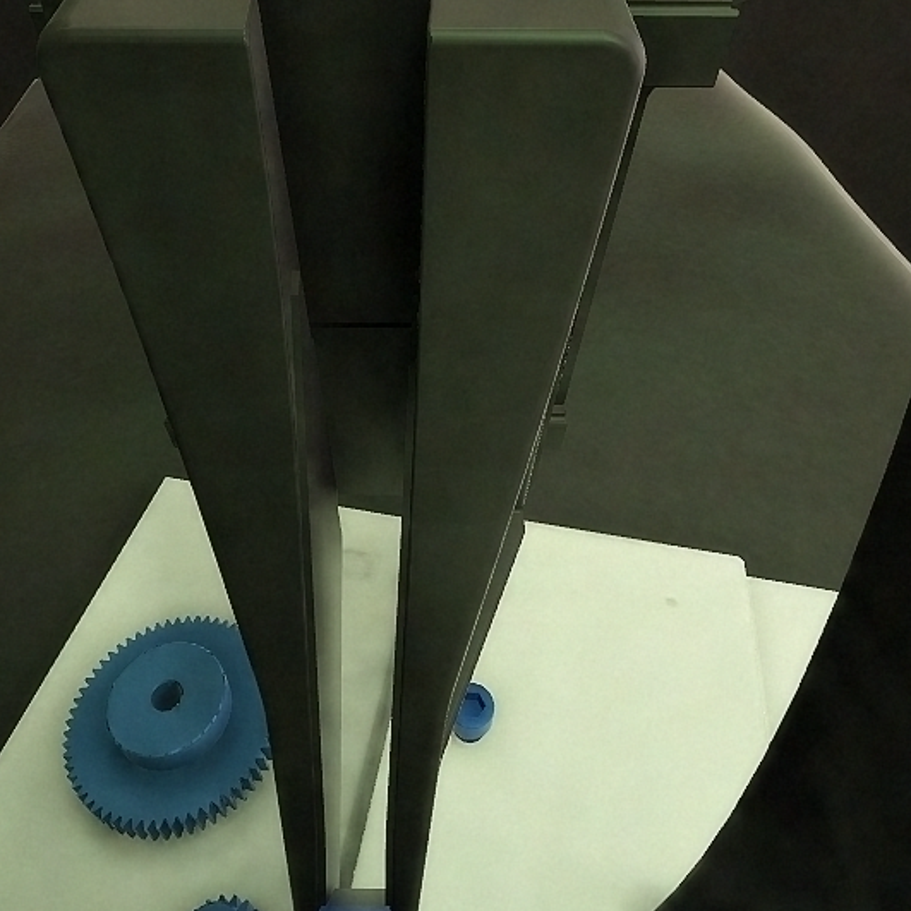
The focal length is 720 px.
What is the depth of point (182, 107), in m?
0.069
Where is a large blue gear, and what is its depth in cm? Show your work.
Location: (126, 735)
Edge pixels: (131, 638), (194, 826)
Apparent span = sqrt((194 - 131)^2 + (826 - 638)^2) = 198 px
Physical span: about 5.9 cm
Distance from the camera = focal length * physical span / apparent span = 720 * 5.9 / 198 = 21.5 cm
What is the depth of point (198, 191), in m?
0.075
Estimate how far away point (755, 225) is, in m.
0.442
